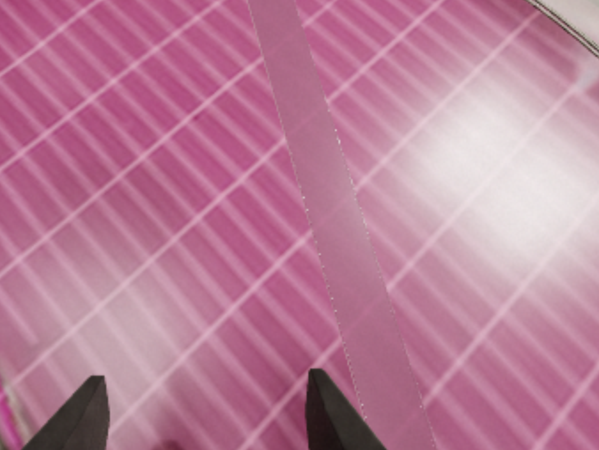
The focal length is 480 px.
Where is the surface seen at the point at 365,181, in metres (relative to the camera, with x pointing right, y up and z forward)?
(0.023, 0.017, 0.179)

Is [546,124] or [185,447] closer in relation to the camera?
[185,447]

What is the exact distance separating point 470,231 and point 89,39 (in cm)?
16.0

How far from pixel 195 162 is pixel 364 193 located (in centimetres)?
6.2

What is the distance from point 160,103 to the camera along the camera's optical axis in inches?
6.76

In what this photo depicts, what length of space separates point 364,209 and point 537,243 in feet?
0.197

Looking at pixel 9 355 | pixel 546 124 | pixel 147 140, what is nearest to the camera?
pixel 9 355

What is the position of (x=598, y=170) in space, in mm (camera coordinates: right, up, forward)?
(107, 22, 194)

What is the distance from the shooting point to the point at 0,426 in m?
0.142

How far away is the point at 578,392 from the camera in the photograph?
170mm

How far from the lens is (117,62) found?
171mm

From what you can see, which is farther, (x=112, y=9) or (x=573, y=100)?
(x=573, y=100)

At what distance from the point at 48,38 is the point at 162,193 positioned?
0.260 feet

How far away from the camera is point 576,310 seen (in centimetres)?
17.8

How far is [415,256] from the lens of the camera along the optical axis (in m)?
0.176

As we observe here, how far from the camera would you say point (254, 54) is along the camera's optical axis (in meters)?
0.183

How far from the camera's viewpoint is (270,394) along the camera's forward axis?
15.7 cm
